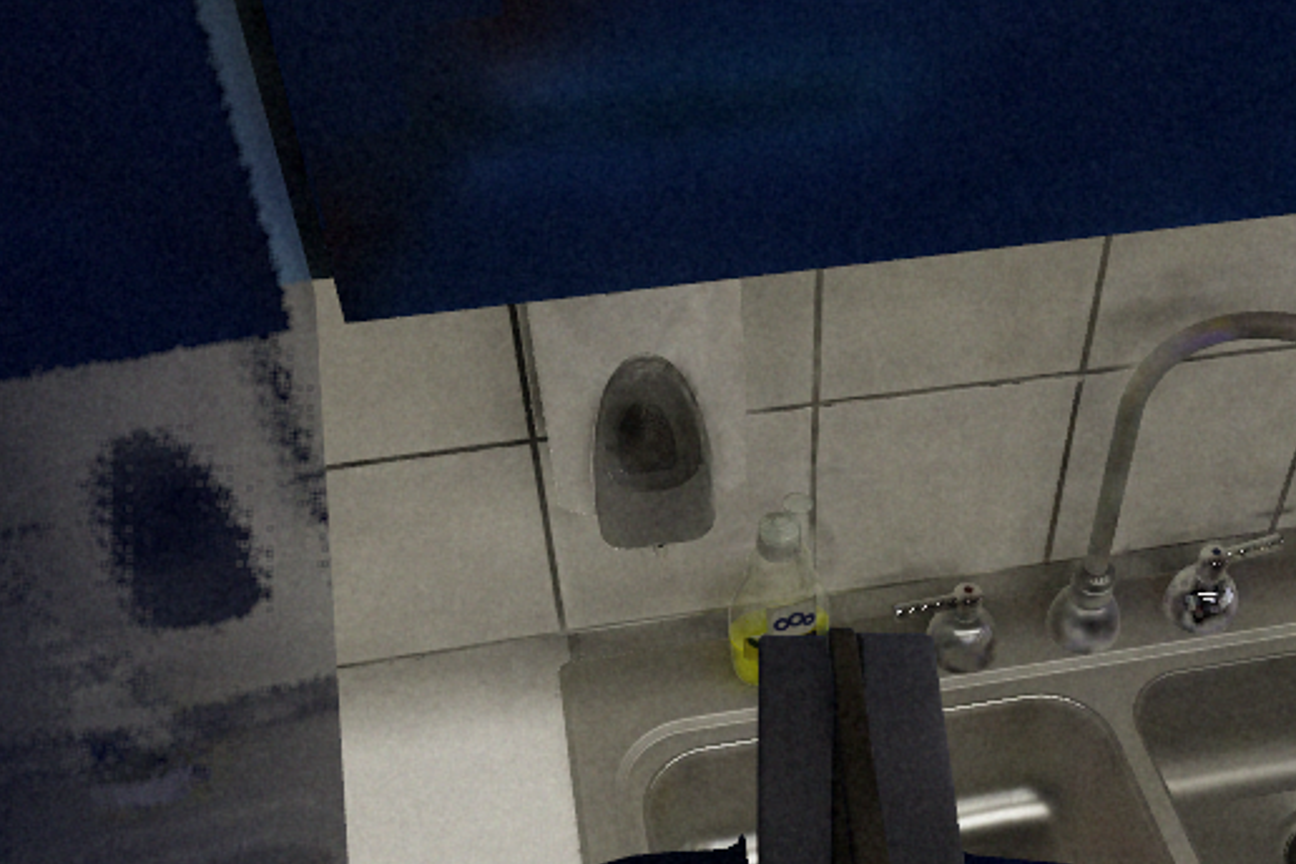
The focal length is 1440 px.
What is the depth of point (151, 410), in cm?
22.7
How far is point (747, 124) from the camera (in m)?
0.461
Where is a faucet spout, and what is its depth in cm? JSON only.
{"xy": [1219, 332], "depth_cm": 91.3}
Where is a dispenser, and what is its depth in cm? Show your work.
Pixel: (641, 486)
Edge pixels: (592, 454), (712, 454)
Span in the image = 712 - 592 = 120 px
Physical span ≈ 7.5 cm
Depth = focal length × physical span / span in the image = 1440 × 7.5 / 120 = 90.0 cm
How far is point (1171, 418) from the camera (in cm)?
111.6
